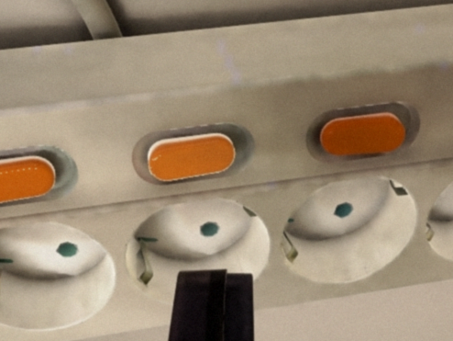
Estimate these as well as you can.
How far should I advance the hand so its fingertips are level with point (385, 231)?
7.2 centimetres
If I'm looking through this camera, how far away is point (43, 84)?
13.7 centimetres
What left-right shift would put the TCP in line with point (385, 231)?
4.6 centimetres to the right
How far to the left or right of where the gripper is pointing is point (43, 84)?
4.2 centimetres to the left
